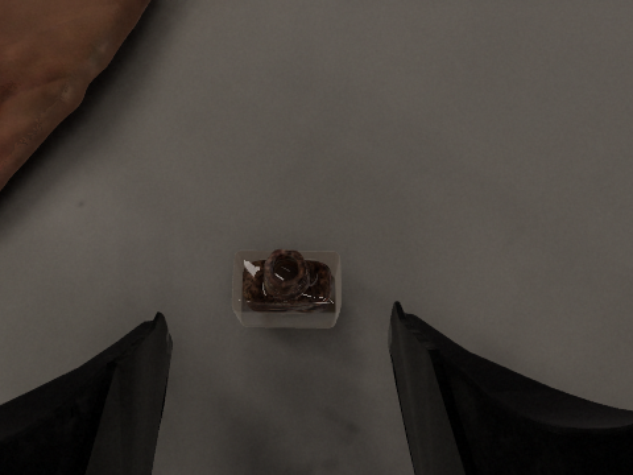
From the wrist camera view, is the spot at pixel (152, 314) on the gripper's left side? (yes/no) yes
How far forward until the jaws are level with the clear container? 0.6 inches
What distance along the pointing axis separates the jaws from the spot at pixel (137, 7)? 5.4 inches
From the wrist camera view, is the spot at pixel (137, 7) on the gripper's left side? (yes/no) yes
From the fingertips, how far forward (along the gripper axis) is the spot at pixel (152, 314)? 1.4 inches
left/right distance from the fingertips to the clear container 0.3 inches right
